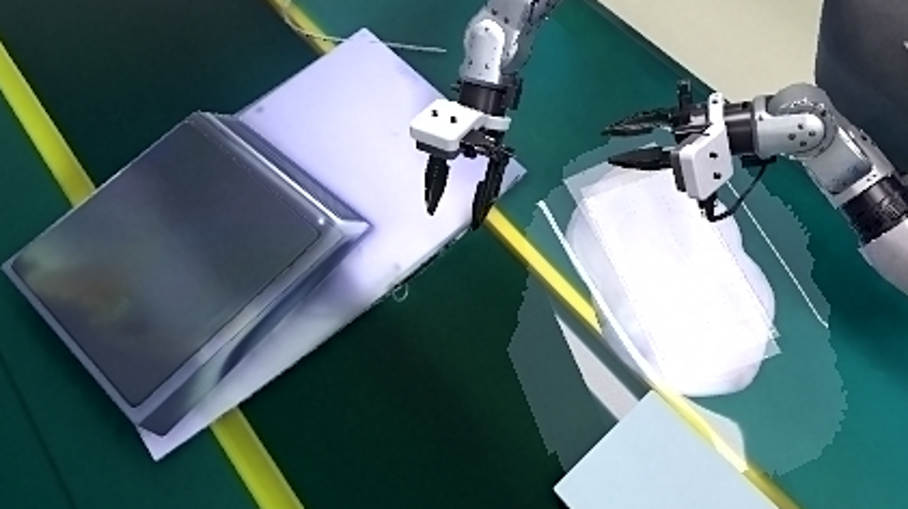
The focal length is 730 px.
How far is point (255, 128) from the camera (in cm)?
96.6
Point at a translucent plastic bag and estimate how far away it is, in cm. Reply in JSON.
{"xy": [661, 268], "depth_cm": 79.9}
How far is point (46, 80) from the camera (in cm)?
105.5
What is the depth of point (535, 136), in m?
0.925
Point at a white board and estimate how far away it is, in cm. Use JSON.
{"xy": [311, 124], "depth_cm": 96.1}
